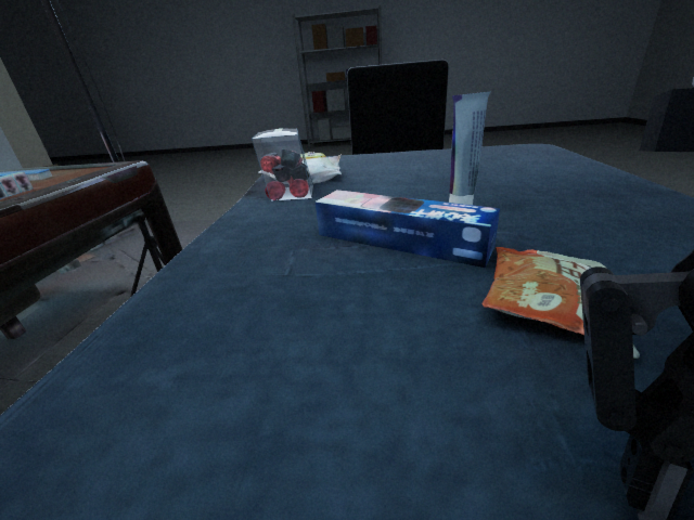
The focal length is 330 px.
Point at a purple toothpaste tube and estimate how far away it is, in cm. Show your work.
Location: (460, 178)
Endpoints: (468, 194), (471, 93)
Span in the image = sqrt((471 - 468)^2 + (194 - 93)^2) = 101 px
Actual span: about 12.6 cm
Distance = focal length * actual span / span in the image = 330 * 12.6 / 101 = 41.2 cm
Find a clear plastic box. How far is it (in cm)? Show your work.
Location: (285, 159)
Endpoints: (274, 130), (292, 199)
Span in the image = sqrt((292 - 274)^2 + (199 - 130)^2) = 71 px
Actual span: about 12.0 cm
Distance = focal length * actual span / span in the image = 330 * 12.0 / 71 = 55.8 cm
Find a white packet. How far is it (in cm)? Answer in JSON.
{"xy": [318, 172], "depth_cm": 67.7}
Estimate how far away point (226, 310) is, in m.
0.311
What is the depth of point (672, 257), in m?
0.336
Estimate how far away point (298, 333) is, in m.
0.275
